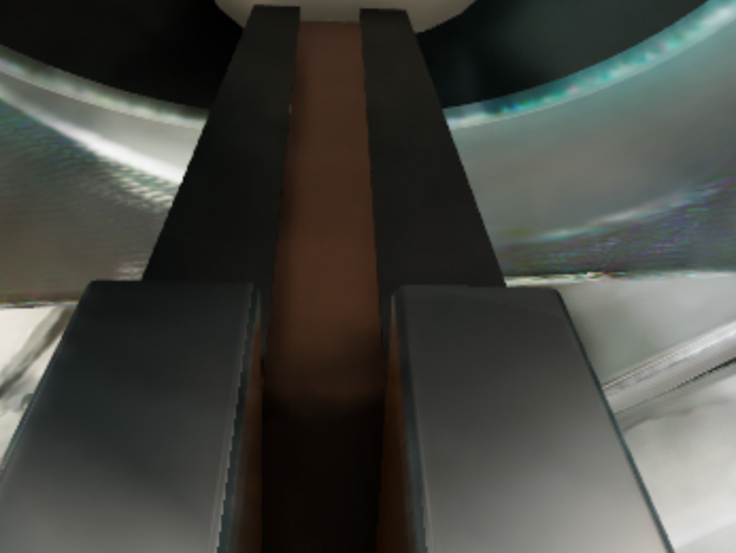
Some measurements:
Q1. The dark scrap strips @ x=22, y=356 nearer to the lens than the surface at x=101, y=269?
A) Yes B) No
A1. B

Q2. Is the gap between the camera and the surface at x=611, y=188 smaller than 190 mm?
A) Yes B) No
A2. A

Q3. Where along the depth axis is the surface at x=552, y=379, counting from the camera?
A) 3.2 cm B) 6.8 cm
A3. A

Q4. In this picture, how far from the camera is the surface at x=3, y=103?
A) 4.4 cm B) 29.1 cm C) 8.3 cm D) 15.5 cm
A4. C

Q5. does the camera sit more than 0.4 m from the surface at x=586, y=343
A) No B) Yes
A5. B

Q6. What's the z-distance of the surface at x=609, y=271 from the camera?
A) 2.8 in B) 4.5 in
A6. B

